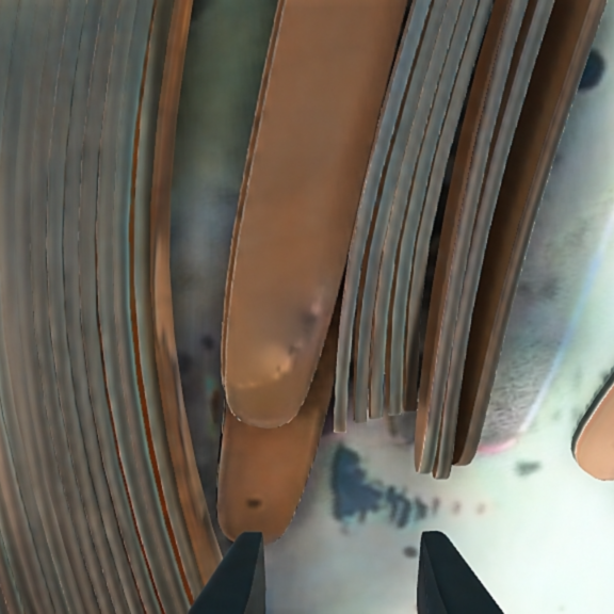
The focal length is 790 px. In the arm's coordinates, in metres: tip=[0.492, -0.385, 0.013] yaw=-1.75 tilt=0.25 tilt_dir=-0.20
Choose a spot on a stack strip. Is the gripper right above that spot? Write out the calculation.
Stack strip: at (156, 139)
Going straight down, the gripper lands at: (337, 430)
Offset right in the picture ≈ -0.033 m
Offset up in the picture ≈ 0.058 m
Picture right, in the arm's axes = (cos(yaw), sin(yaw)) = (cos(-1.75), sin(-1.75)) = (-0.178, -0.984)
Picture up, in the arm's axes = (-sin(yaw), cos(yaw)) = (0.984, -0.178)
Move = offset right * picture right + offset up * picture up = -0.033 * (-0.178, -0.984) + 0.058 * (0.984, -0.178) = (0.063, 0.022) m
New position = tip + move = (0.492, -0.385) + (0.063, 0.022) = (0.555, -0.363) m
Distance to move = sqrt(0.063^2 + 0.022^2) = 0.067 m
Lined up (within 0.02 m)? 0.067 >= 0.02, so no
